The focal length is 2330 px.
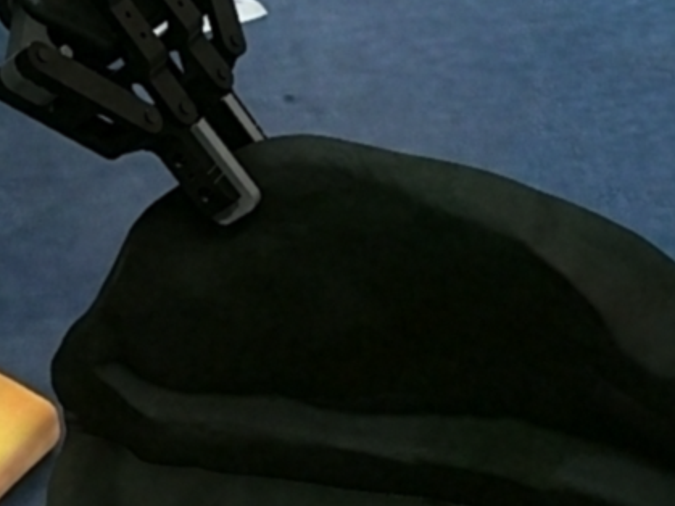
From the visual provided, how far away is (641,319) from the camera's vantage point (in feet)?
2.778

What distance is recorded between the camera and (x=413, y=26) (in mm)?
1332

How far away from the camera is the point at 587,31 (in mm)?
1333

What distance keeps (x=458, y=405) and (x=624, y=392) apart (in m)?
0.081

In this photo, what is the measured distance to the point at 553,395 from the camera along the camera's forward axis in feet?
2.963

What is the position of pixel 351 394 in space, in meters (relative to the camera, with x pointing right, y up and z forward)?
(0.006, -0.056, 0.925)

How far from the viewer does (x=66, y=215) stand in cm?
122.0

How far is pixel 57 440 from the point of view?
1110 mm

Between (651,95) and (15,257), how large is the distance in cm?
36.6

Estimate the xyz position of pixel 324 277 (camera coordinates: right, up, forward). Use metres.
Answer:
(-0.005, -0.009, 0.880)

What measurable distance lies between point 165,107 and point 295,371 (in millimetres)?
142

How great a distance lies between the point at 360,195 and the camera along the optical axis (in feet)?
2.786

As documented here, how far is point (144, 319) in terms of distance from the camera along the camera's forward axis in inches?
36.07

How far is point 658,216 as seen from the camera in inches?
48.49

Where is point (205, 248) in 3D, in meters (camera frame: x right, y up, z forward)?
(-0.050, 0.002, 0.882)
